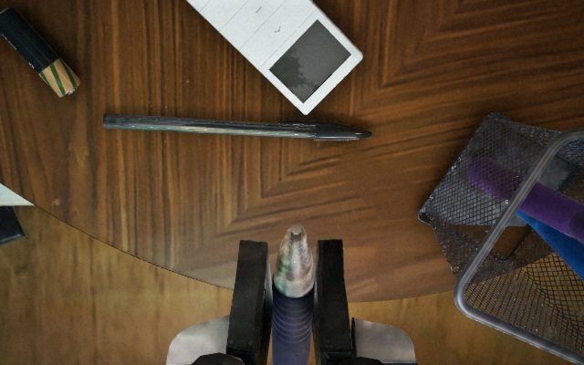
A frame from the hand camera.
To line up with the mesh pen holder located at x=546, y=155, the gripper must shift right.
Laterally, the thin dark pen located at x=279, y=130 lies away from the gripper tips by 7 mm left.
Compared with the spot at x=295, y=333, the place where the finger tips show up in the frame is higher.
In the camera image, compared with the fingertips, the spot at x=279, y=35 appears higher.
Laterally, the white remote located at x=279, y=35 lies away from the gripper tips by 7 mm left.
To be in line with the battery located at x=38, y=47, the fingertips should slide 128 mm left.
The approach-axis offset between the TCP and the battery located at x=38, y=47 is 181 mm.
